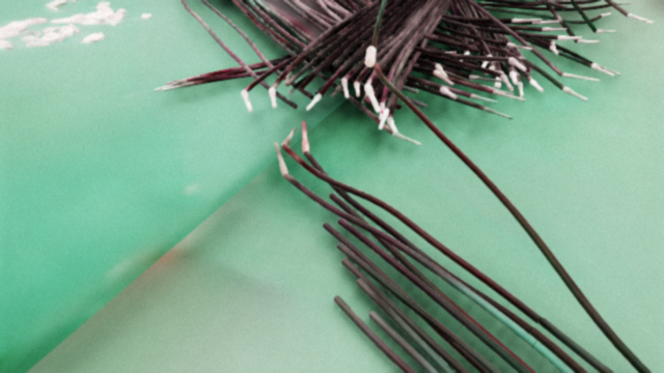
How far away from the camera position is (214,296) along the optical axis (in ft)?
0.801

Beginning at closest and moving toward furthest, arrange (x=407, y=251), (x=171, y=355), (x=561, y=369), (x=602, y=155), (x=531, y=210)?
(x=561, y=369) → (x=171, y=355) → (x=407, y=251) → (x=531, y=210) → (x=602, y=155)

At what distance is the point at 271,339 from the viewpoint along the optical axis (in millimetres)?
226

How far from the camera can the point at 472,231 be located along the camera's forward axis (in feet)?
0.910

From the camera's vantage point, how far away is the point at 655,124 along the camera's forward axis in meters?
0.358

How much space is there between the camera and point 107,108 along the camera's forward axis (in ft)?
1.254

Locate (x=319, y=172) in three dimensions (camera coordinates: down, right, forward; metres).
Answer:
(-0.007, -0.007, 0.293)

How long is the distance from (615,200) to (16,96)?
38.4 cm

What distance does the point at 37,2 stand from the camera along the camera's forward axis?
1.835 ft

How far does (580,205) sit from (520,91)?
116 mm

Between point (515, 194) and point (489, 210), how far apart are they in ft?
0.071

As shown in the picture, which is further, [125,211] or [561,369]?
[125,211]

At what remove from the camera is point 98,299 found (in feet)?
0.799

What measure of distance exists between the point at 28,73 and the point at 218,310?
29.4 cm

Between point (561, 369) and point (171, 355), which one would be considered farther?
point (171, 355)

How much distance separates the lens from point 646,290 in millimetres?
245

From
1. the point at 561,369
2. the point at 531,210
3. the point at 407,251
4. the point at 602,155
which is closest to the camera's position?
the point at 561,369

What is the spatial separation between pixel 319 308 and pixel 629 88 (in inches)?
11.45

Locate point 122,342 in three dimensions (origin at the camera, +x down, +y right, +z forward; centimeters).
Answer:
(6.1, -8.2, 22.5)

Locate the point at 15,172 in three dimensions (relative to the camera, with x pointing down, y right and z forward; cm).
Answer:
(-0.8, -17.7, 32.2)

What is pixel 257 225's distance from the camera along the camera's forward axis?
0.282 metres

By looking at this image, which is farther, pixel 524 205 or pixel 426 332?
pixel 524 205

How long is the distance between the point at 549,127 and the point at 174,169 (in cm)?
22.7
